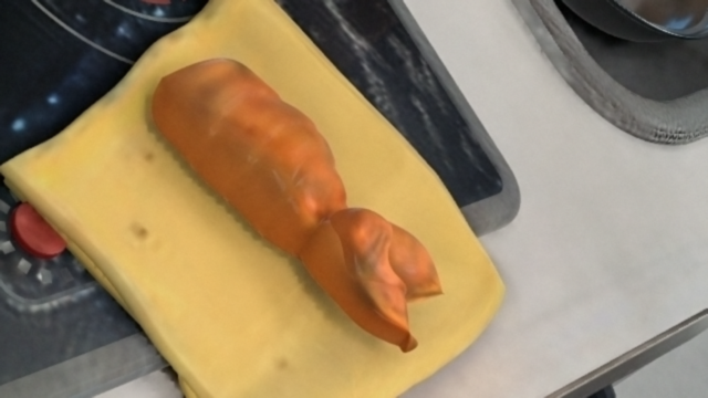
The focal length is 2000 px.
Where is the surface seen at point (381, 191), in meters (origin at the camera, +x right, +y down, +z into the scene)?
(0.006, -0.002, 0.465)

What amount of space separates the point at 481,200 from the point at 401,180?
0.039m

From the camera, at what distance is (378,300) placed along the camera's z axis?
1.393ft

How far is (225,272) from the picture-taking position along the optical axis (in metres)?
0.421

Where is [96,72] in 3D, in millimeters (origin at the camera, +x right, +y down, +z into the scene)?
(-56, -28, 436)

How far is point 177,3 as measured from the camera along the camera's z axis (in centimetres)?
46.6

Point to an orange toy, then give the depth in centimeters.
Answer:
(266, 166), 42.2 centimeters

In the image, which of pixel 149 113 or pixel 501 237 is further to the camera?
pixel 501 237

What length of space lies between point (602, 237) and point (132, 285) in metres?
0.174

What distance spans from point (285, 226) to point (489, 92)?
0.417ft

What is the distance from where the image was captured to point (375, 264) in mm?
427

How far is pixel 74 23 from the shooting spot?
44.0 cm

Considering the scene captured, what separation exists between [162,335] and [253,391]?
0.023 meters

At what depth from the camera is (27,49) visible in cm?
42.6

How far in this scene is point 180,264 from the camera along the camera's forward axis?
16.28 inches

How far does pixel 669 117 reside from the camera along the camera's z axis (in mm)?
579

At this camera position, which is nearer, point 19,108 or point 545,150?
point 19,108

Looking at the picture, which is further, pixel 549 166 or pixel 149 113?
pixel 549 166
